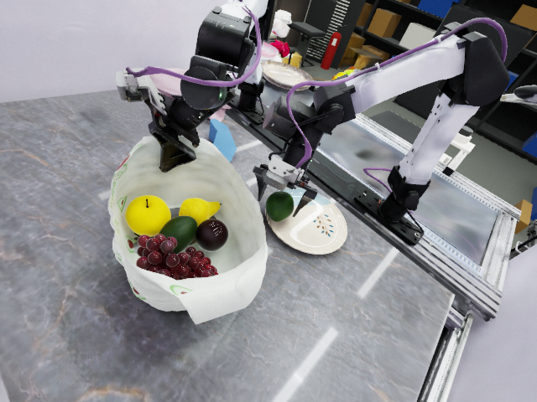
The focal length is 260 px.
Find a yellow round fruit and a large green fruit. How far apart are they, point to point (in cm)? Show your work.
Yellow round fruit: pixel (150, 216), depth ≈ 47.6 cm
Large green fruit: pixel (284, 208), depth ≈ 58.4 cm
Difference in the image plane ≈ 24.7 cm
Depth difference = 58.4 - 47.6 = 10.8 cm
Straight-line distance = √(difference in the image plane² + depth difference²) = √(24.7² + 10.8²) = 27.0 cm
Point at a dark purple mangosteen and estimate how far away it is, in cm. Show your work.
Pixel: (218, 234)
Edge pixels: (204, 250), (219, 220)
Span in the image = √((219 - 204)² + (250 - 220)²) = 34 px
Physical span ≈ 6.3 cm
Distance = focal length × physical span / span in the image = 260 × 6.3 / 34 = 48.2 cm
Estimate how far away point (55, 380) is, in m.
0.34
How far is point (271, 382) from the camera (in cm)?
40.2
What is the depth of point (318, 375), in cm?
42.5
